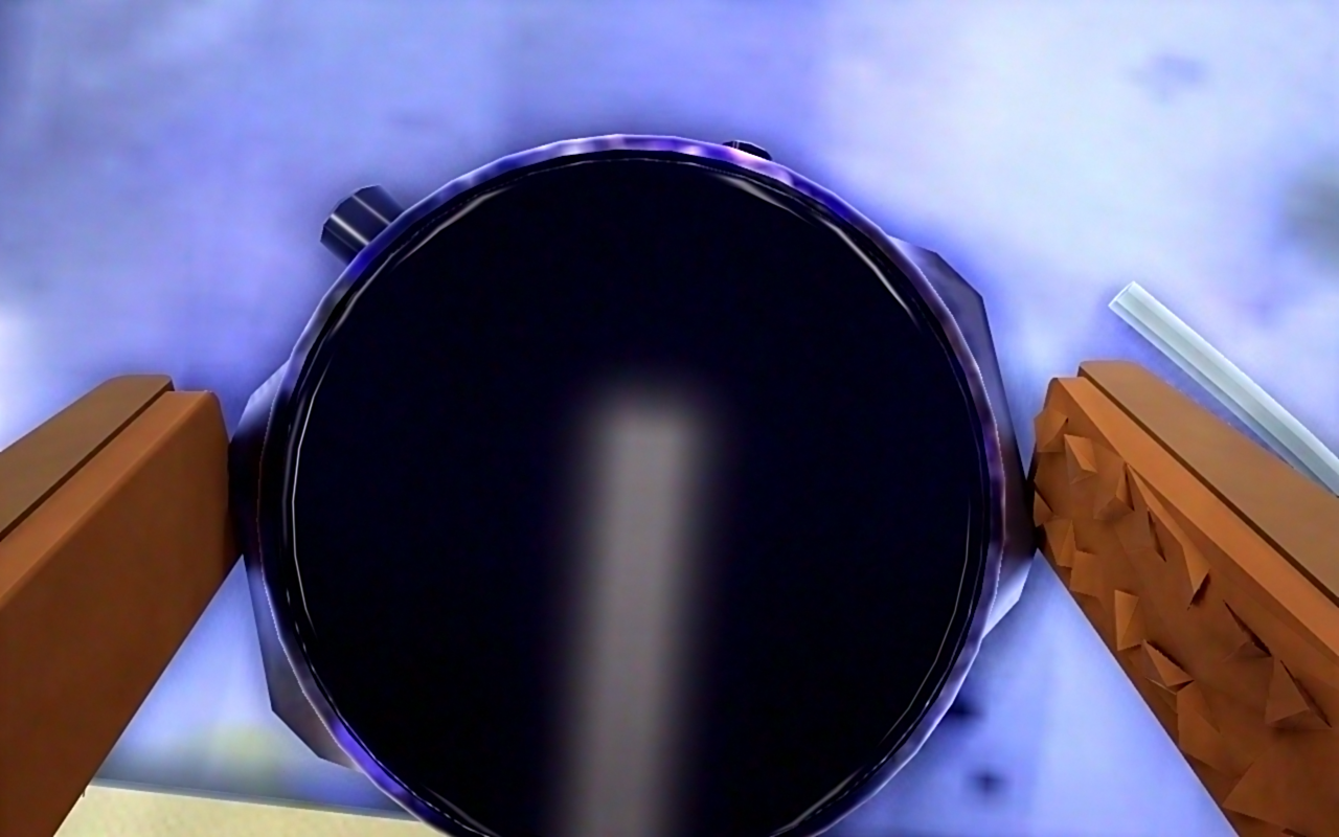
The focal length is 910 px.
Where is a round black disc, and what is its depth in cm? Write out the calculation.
Location: (711, 412)
Edges: (277, 497), (984, 497)
Size in pixels = 984 - 277 = 707 px
True size ~ 4.4 cm
Depth = focal length * true size / size in pixels = 910 * 4.4 / 707 = 5.7 cm
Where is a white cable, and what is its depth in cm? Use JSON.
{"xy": [1252, 407], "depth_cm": 6.8}
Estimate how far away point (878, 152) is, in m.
0.07
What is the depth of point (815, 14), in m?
0.07
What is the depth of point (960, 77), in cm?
7.4
